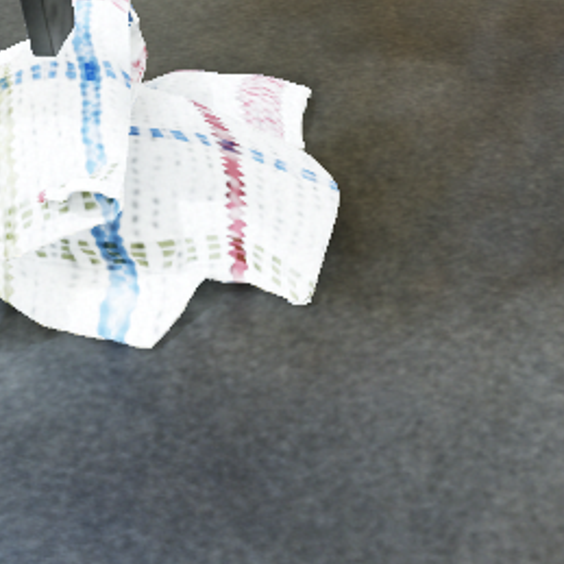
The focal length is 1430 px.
Question: Tell me whether pixel column 521, row 541 is closer to the camera than the white checkered cloth seen at column 181, row 184. Write 1 for yes and 0 for no.
Answer: 1

Question: Compute the depth of pixel column 384, row 131 in camera coordinates. [centimeters] No need to be exact.
Answer: Estimated at 52 cm.

Question: Can you tell me which is farther away, pixel column 131, row 136 or pixel column 325, row 27?
Answer: I think pixel column 325, row 27.

Question: Farther one, pixel column 536, row 116 or pixel column 371, row 295?
Answer: Pixel column 536, row 116, I'd say.

Question: How far does pixel column 255, row 353 lie from the point of view of this shot, in centimeters? No need to be exact.
Answer: Close to 43 cm.

